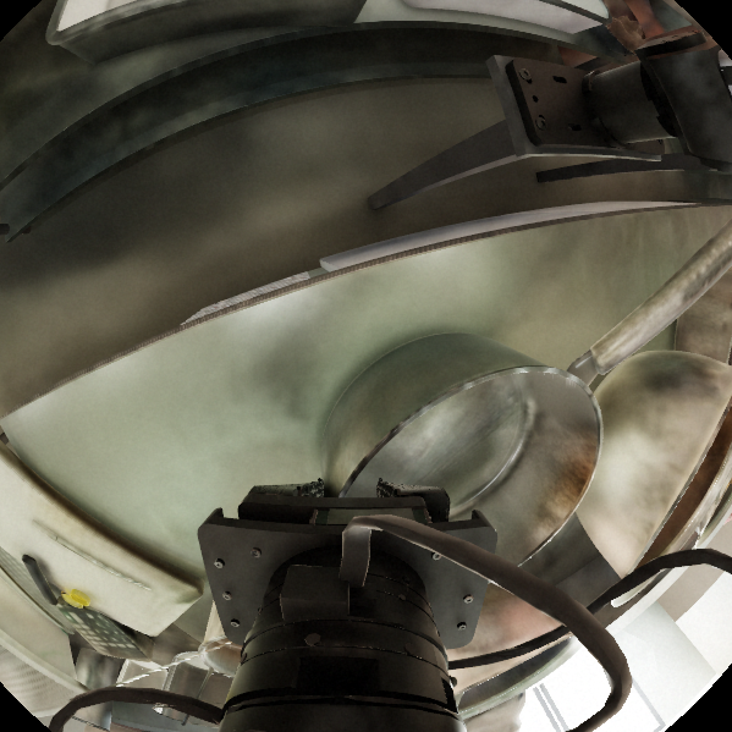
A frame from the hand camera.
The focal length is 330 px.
(1) Please compute the straight-line distance between the surface at (x=362, y=319) and the cream-white rectangular slab at pixel (x=176, y=590). Use centimetres.
Solution: 31.5 centimetres
(2) So how far away from us is the surface at (x=362, y=319) in this picture? Use centimetres.
Solution: 20.4 centimetres
(3) How far into the scene is the dark calculator at pixel (x=120, y=637), counting from the camera? Use centimetres.
Solution: 25.2 centimetres
(4) delta depth the surface at (x=77, y=361) vs the steel saucepan at pixel (x=523, y=431)? Use centimetres.
Solution: 59.2 centimetres
